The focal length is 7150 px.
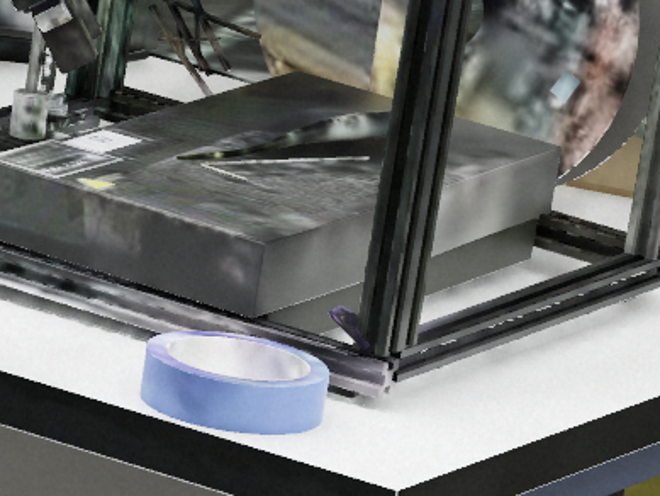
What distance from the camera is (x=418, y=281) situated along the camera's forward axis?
3941 millimetres

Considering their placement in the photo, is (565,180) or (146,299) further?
(565,180)

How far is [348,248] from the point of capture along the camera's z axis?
4.048 metres

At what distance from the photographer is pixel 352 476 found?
379.8cm

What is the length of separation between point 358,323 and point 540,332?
25.5 centimetres

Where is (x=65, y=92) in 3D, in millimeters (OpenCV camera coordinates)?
(-163, -95, 4394)

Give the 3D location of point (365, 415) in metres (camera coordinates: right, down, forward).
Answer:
(0.020, 0.092, 3.920)

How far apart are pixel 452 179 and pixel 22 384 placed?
0.383 meters

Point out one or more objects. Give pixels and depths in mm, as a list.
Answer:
- blue tape roll [258,374]: 3925 mm

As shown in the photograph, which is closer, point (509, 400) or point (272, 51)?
point (509, 400)

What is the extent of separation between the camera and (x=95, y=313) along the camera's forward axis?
13.142ft

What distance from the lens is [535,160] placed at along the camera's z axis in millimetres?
4252

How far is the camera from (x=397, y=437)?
12.753 ft

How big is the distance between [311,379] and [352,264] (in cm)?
20.2

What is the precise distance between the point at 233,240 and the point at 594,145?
0.455m

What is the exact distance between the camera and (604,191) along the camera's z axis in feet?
14.824

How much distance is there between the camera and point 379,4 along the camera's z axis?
440.3 cm
